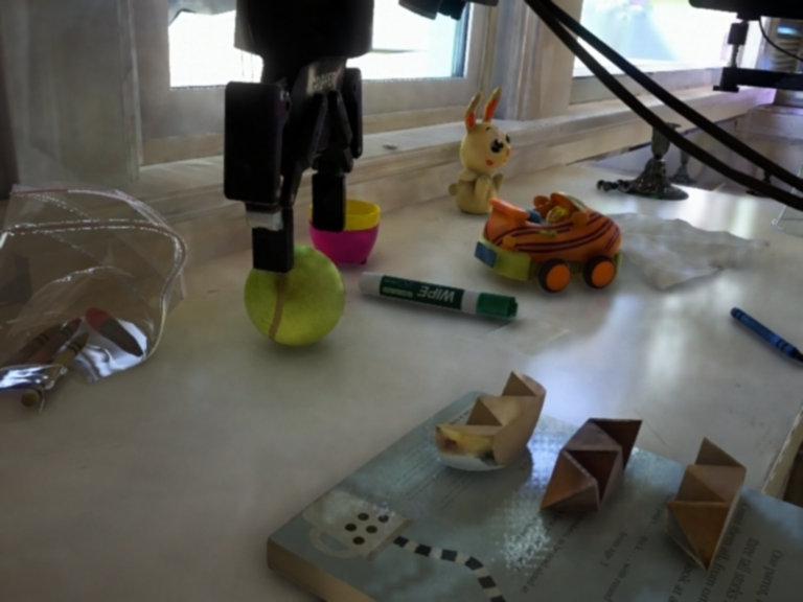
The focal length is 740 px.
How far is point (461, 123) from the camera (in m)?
0.956
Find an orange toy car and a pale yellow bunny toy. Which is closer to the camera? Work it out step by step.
Orange toy car: at (594, 244), depth ≈ 60.2 cm
Pale yellow bunny toy: at (484, 140), depth ≈ 77.1 cm
Comparison: 60.2 < 77.1
Answer: orange toy car
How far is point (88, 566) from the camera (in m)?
0.281
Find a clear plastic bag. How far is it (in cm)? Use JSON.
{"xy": [76, 298], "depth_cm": 38.5}
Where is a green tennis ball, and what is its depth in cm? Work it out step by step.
Pixel: (298, 296)
Edge pixels: (252, 322), (340, 273)
Size in the image = √((340 − 252)² + (322 − 273)²) = 101 px
Actual size ≈ 6.2 cm
Distance = focal length × actual size / size in the image = 740 × 6.2 / 101 = 45.4 cm
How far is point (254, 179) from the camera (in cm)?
36.7
